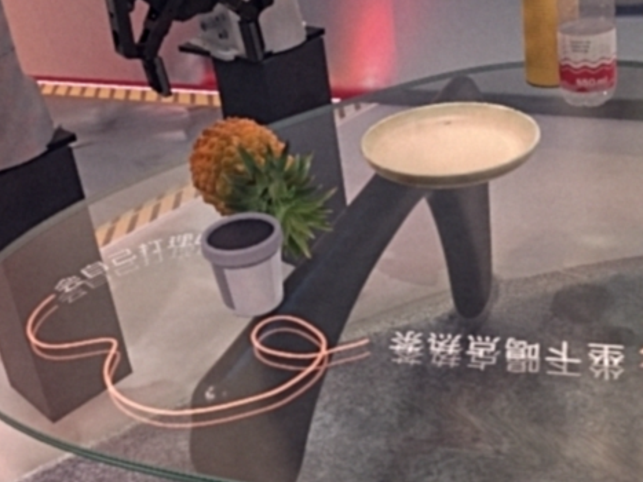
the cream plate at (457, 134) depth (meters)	0.992
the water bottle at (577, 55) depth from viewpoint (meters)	0.981
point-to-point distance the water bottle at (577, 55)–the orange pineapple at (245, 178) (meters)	0.440
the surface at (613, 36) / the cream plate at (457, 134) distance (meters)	0.209
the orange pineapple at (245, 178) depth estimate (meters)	0.792
